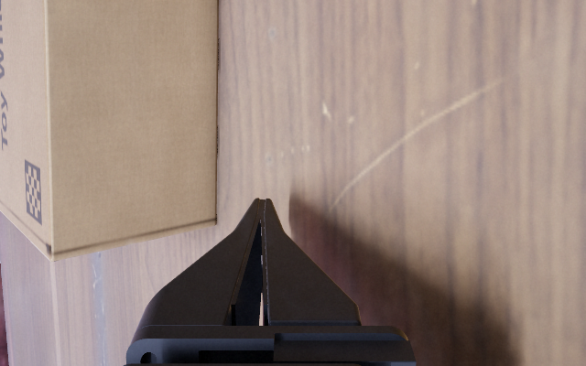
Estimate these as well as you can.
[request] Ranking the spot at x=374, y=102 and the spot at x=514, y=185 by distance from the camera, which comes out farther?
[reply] the spot at x=374, y=102
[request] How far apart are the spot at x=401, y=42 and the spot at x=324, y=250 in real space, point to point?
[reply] ~7.4 cm
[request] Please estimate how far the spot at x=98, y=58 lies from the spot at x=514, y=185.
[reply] ~14.9 cm
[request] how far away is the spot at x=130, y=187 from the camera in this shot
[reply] ~24.2 cm
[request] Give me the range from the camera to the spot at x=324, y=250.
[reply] ~21.3 cm
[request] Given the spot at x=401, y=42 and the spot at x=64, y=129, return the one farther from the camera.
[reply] the spot at x=64, y=129
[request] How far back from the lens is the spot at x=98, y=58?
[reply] ~22.5 cm
